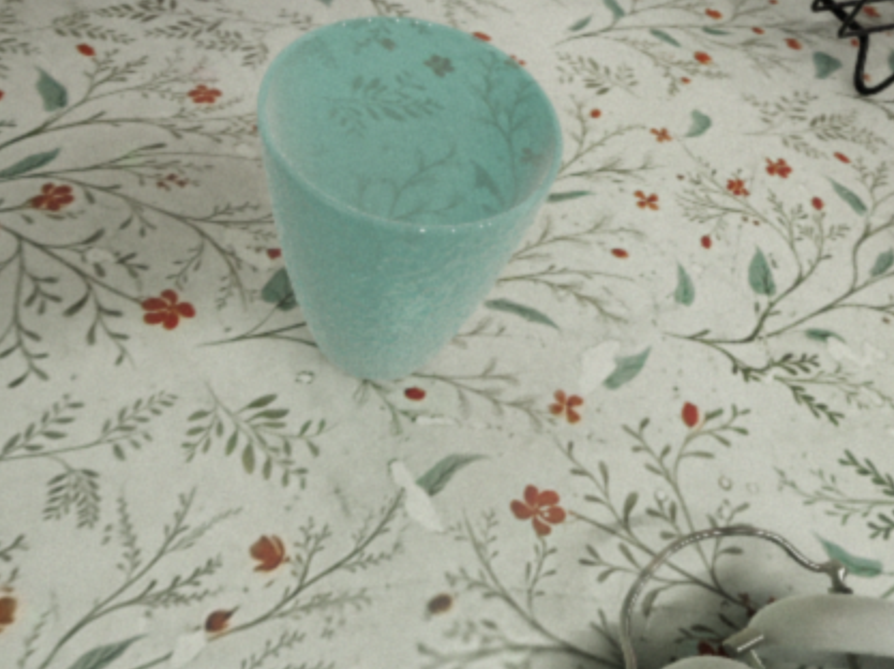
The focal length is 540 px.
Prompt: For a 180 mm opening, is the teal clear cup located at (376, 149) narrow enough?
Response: Yep

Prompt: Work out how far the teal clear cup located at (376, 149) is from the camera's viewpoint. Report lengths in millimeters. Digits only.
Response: 186

